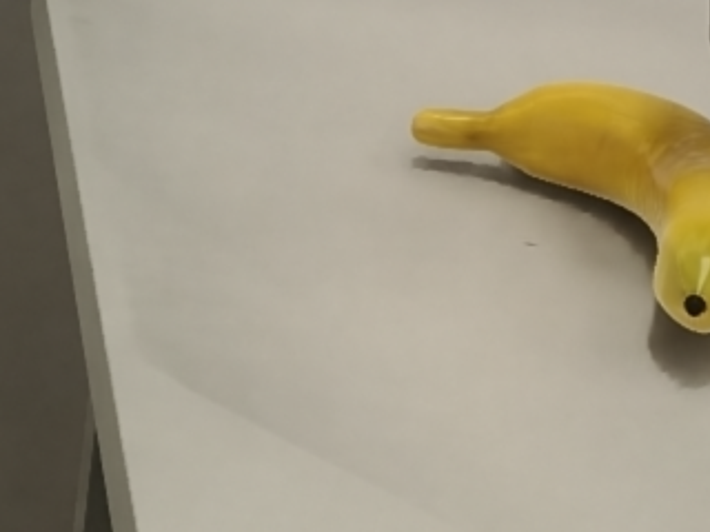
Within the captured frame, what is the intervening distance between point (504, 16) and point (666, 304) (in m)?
0.327

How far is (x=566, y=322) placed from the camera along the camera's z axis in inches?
51.36

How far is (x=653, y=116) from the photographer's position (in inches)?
54.49

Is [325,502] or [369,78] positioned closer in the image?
[325,502]

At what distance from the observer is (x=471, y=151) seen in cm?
144.1

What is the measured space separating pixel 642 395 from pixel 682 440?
0.102ft

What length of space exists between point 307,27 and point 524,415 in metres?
0.341

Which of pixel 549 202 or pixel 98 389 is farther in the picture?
pixel 549 202

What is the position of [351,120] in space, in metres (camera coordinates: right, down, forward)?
(-0.001, -0.046, 1.455)

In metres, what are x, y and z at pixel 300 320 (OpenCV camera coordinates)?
(-0.015, 0.015, 1.280)

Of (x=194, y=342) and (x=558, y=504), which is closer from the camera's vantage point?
(x=558, y=504)

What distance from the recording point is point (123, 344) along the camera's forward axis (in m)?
1.245

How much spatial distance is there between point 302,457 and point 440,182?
0.785 ft

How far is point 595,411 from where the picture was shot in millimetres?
1242

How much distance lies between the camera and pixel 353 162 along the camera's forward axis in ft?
4.646

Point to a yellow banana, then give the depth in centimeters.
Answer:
(684, 198), 131.9 centimeters

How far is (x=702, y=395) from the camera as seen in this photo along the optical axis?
49.72 inches

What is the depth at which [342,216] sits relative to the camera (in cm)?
136.8
